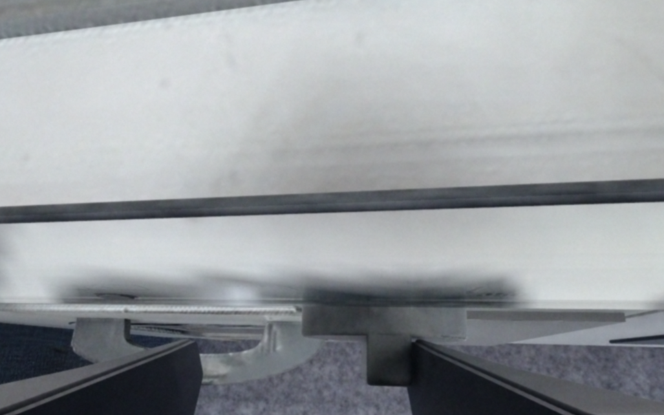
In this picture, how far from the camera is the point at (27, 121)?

76 mm or so.

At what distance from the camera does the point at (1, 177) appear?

I'd estimate 74 mm.

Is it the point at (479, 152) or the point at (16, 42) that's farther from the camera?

That would be the point at (16, 42).

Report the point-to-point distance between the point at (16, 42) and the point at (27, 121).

About 18 mm.

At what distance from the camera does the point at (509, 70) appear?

Roughly 64 mm.

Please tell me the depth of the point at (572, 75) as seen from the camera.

62 mm.

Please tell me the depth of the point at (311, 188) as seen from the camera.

It's roughly 64 mm from the lens.

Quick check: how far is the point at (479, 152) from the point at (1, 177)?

74 mm

